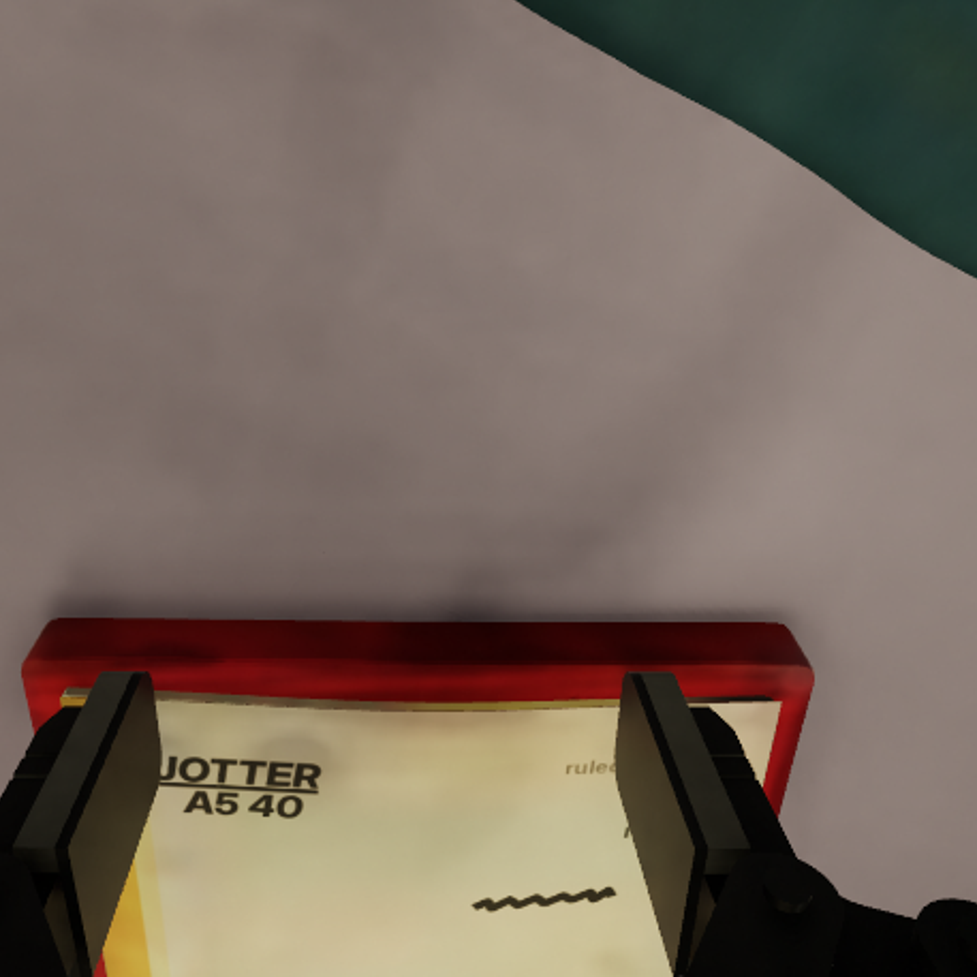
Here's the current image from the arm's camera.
[request] how far ahead along the gripper direction is the red flat box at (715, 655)
In m, please.
[reply] 0.038 m
[request] In the approach direction, what's the distance between the fingertips and the point at (490, 114)? In m, please.
[reply] 0.046 m
[request] For the point at (424, 864), what's the left/right correction for the gripper? In m, please.
[reply] 0.007 m right
[request] Which direction, up or down in its own view, must the hand go to point right at the point at (490, 114)?
[reply] up
[request] For the next grasp on the red flat box, shift left or shift right?
[reply] right
[request] the point at (492, 740) less than 0.03 m from the end effector fingertips
[reply] no
